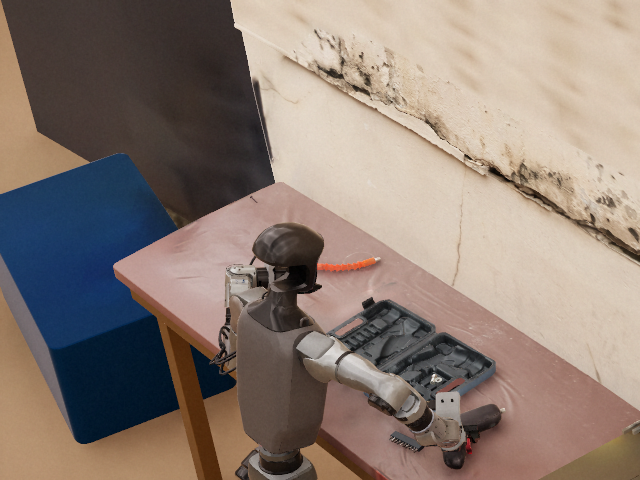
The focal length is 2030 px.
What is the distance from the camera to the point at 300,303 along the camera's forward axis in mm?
4766

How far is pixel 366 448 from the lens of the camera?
4294 millimetres

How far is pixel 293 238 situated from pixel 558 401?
28.01 inches

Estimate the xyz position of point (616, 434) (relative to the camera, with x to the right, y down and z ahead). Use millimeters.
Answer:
(614, 403, 4201)

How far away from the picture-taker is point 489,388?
439.4cm

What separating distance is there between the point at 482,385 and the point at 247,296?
565 millimetres

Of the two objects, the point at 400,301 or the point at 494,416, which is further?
the point at 400,301

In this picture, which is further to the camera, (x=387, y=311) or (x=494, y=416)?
(x=387, y=311)

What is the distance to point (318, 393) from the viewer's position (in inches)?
163.56

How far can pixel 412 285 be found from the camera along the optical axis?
15.599 ft

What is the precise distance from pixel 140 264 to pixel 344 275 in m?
0.53

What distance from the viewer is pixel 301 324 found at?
13.431ft

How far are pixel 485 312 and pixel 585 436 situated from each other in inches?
19.93

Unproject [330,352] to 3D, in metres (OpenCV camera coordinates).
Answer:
(0.021, 0.223, 4.019)

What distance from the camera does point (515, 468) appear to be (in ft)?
13.67

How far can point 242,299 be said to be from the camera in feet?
13.93

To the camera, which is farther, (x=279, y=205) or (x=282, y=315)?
(x=279, y=205)
